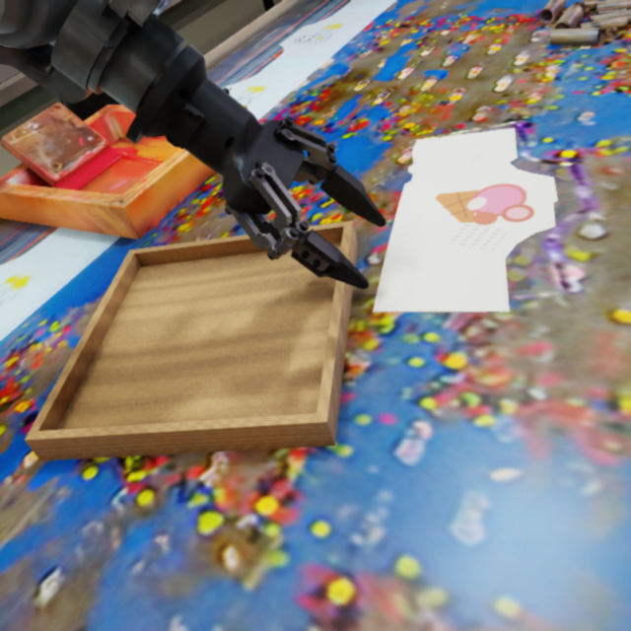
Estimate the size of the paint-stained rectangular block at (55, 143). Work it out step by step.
Physical size ~ 11.3 cm
Edges: (27, 121), (96, 176)
Size in pixels = sqrt((96 - 27)**2 + (176 - 121)**2) = 88 px
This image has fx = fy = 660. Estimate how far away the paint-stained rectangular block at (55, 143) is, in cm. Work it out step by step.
Distance from the camera = focal length * physical size / size in pixels = 660 * 11.3 / 88 = 84.8 cm
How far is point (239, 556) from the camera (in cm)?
39.9
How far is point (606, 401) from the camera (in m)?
0.42
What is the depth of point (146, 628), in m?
0.38
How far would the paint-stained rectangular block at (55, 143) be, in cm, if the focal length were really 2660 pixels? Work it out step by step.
Distance from the camera = focal length * physical size / size in pixels = 2660 * 11.3 / 88 = 341.6 cm
